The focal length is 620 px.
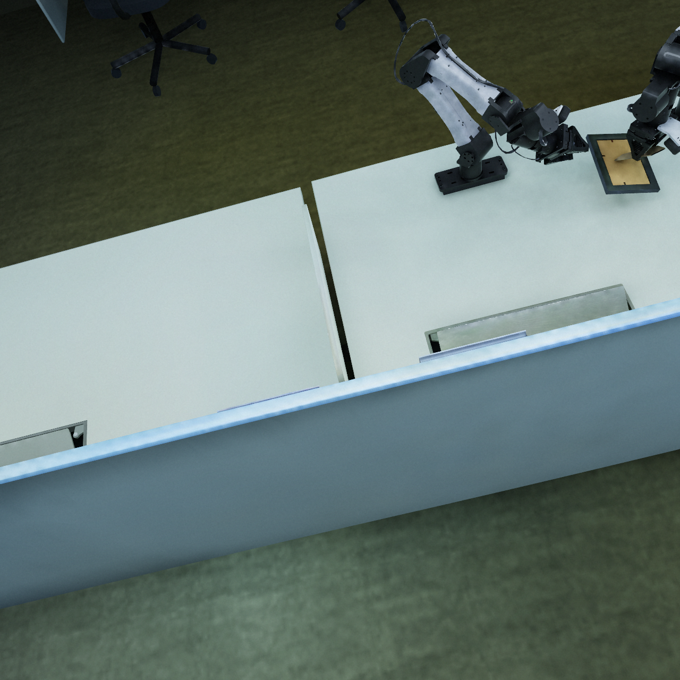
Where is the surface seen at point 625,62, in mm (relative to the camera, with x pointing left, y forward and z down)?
(-1367, 2975, -1326)

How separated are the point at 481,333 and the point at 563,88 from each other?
2010 mm

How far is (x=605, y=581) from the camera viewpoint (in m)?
1.906

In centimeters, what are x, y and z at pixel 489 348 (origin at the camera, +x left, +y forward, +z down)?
(-29.5, 123.2, 1.7)

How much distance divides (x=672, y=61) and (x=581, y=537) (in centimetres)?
138.5

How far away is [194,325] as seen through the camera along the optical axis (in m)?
1.727

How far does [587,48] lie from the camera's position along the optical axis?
10.078 ft

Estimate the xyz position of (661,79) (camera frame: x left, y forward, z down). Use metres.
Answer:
(-0.718, 1.390, -0.582)

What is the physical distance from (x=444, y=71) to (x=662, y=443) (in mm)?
1321

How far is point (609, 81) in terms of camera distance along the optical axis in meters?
2.934

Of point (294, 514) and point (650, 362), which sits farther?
point (294, 514)

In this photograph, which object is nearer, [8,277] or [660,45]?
[8,277]

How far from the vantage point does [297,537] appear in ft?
6.999

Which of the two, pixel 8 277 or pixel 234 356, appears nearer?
pixel 234 356

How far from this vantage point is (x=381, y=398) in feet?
4.242

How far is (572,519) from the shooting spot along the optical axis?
2.011 m

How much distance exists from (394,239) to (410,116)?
1.552m

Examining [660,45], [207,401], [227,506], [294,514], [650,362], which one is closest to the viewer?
[650,362]

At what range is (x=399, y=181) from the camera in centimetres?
185.5

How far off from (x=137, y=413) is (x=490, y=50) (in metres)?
2.642

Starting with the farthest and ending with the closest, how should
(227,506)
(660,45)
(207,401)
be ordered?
(660,45)
(227,506)
(207,401)

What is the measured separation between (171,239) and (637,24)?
2.644 meters

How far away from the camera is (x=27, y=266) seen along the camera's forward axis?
76.98 inches
